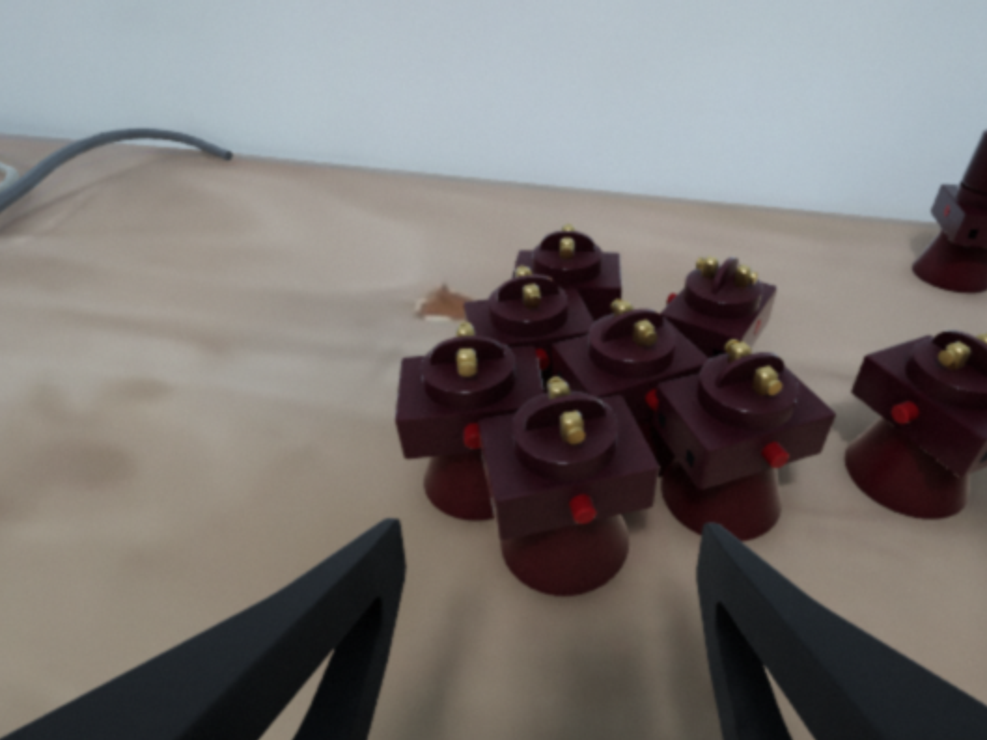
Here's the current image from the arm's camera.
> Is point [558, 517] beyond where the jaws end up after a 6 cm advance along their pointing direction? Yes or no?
no
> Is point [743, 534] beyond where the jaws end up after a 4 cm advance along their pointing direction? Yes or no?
yes
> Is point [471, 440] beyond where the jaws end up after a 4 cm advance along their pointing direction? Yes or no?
yes
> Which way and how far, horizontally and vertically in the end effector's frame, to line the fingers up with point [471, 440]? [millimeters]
The sideways and vertical offset from the gripper's axis to point [471, 440] is 27 mm left and 16 mm down.
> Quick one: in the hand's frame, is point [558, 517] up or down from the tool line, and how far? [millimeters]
The TCP, moving up or down in gripper coordinates to center on point [558, 517], needs to go 27 mm down.
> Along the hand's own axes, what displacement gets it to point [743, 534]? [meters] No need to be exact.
Shift 0.06 m right, 0.05 m down and 0.06 m forward.
